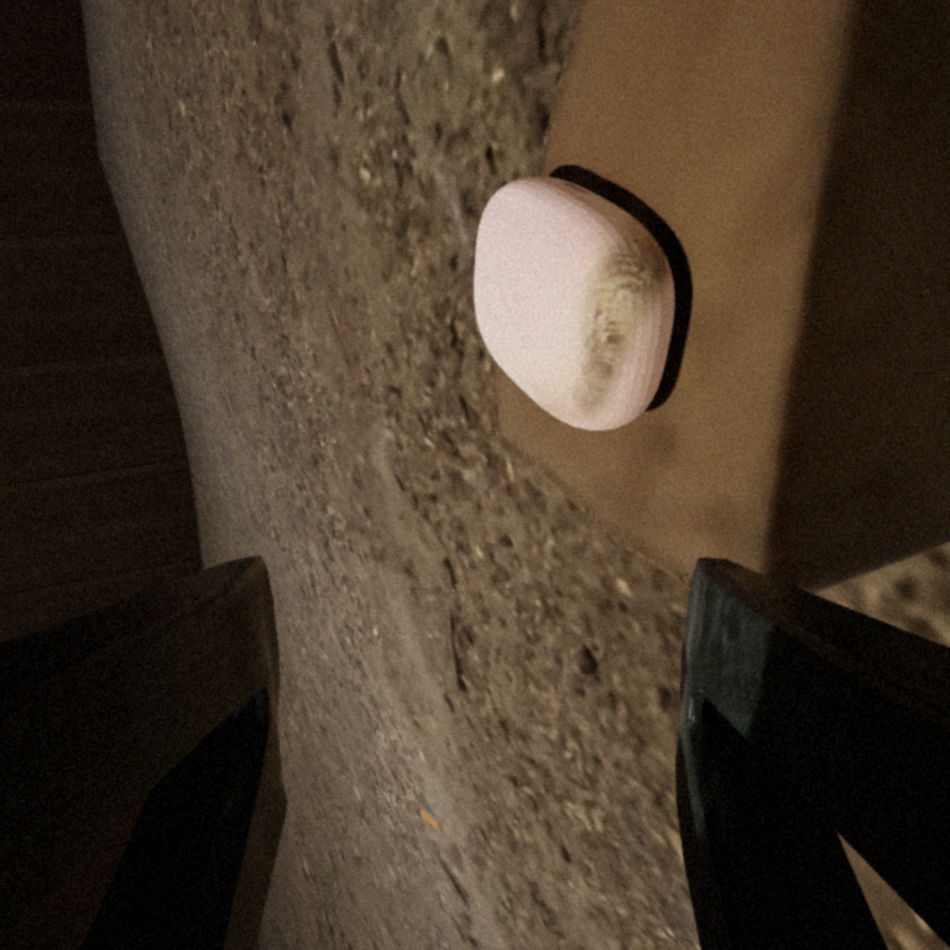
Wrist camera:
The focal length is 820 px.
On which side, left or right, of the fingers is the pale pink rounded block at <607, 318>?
I'd say right.
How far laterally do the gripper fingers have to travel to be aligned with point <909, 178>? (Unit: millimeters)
75 mm to the right, more or less.
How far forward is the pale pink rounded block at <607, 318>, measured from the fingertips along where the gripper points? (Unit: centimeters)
9.7 cm along the approach axis.
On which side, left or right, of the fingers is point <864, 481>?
Right.
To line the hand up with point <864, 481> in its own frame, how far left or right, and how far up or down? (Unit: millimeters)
Shift 82 mm to the right and 31 mm down.
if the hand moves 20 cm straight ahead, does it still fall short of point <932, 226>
no
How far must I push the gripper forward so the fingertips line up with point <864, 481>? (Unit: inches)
Close to 3.8 in.
